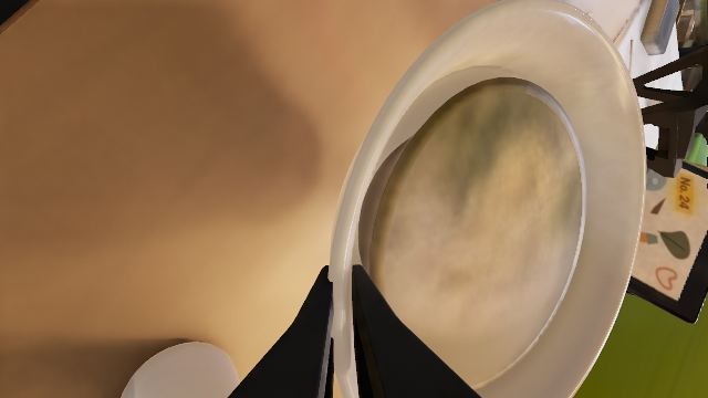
Which of these two is further from the camera: the spot at x=18, y=314, the small flat box @ x=652, y=42?
the small flat box @ x=652, y=42
Estimate the camera's range to the spot at x=594, y=318.
7.5 inches
how far away is the spot at x=636, y=135 from the camera in this shot
6.7 inches
Is it the spot at x=135, y=18 or the spot at x=248, y=222 that's closer to the camera?
the spot at x=135, y=18
Which is farther from the spot the photo was taken from, the spot at x=596, y=290 or the spot at x=94, y=100?
the spot at x=596, y=290
